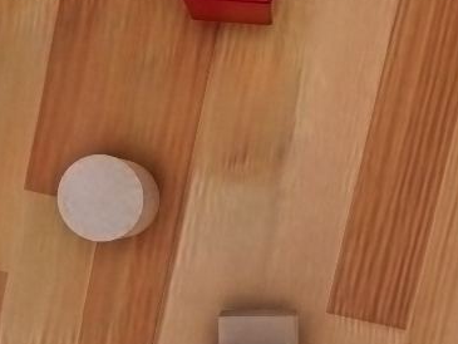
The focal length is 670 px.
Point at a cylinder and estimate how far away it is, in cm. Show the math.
Pixel: (122, 192)
Endpoints: (108, 155), (108, 241)
Apparent size = 241 − 155 = 86 px
True size ≈ 2.8 cm
Depth = focal length × true size / apparent size = 670 × 2.8 / 86 = 21.8 cm
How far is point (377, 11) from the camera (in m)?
0.245
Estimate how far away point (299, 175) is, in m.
0.250
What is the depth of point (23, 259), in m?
0.253
